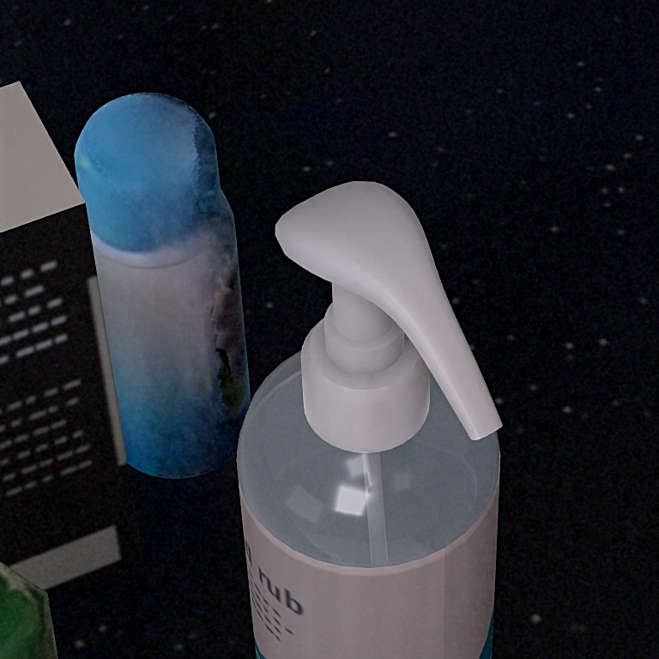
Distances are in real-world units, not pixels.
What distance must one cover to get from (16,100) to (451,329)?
0.153m

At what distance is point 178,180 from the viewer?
63.9 cm

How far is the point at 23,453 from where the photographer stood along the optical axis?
2.138ft

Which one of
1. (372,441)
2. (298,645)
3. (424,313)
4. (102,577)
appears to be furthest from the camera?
(102,577)

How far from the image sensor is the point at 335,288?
544mm

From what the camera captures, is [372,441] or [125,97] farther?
[125,97]

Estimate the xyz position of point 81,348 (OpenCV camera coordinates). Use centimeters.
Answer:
(-6.5, 0.5, 63.1)

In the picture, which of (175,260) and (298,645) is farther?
(175,260)

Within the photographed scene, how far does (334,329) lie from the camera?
555 millimetres

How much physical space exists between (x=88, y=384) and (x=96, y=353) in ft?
0.039

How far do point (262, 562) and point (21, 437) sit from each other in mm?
85

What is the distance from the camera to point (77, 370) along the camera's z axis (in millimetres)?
636

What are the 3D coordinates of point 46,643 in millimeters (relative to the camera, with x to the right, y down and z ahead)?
(-65, 73, 559)

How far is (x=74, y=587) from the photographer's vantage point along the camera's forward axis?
708 mm

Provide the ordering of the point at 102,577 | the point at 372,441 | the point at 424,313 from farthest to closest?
the point at 102,577 → the point at 372,441 → the point at 424,313

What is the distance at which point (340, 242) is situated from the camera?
1.727 feet

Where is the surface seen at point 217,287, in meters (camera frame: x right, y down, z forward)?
(-0.031, -0.012, 0.674)

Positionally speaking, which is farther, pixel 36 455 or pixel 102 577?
pixel 102 577

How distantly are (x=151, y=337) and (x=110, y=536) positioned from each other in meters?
0.062

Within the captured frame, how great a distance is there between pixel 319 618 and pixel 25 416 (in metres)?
0.100

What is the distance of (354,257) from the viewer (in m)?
0.523

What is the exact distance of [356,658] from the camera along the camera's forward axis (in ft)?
2.004

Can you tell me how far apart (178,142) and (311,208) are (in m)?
0.112
